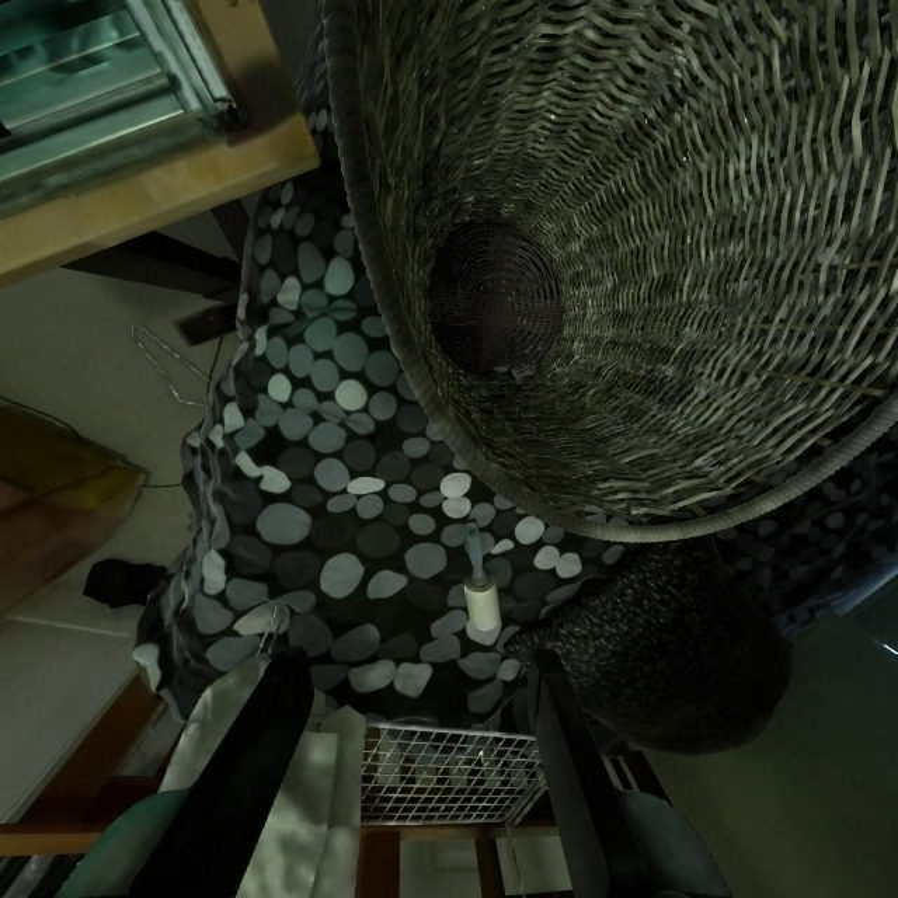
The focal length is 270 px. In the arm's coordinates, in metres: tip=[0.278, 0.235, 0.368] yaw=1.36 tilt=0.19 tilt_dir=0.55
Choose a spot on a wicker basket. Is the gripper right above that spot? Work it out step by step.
Wicker basket: at (386, 100)
Going straight down, the gripper lands at: (412, 407)
Offset right in the picture ≈ -0.003 m
Offset up in the picture ≈ 0.161 m
Picture right, in the arm's axes = (cos(yaw), sin(yaw)) = (cos(1.36), sin(1.36)) = (0.209, 0.978)
Picture up, in the arm's axes = (-sin(yaw), cos(yaw)) = (-0.978, 0.209)
Move = offset right · picture right + offset up · picture up = -0.003 · (0.209, 0.978) + 0.161 · (-0.978, 0.209) = (-0.158, 0.031) m
Target = tip + move = (0.278, 0.235) + (-0.158, 0.031) = (0.120, 0.266) m
Distance to move = √((-0.158)² + 0.031²) = 0.161 m
Lined up (within 0.02 m)? 0.161 ≥ 0.02, so no
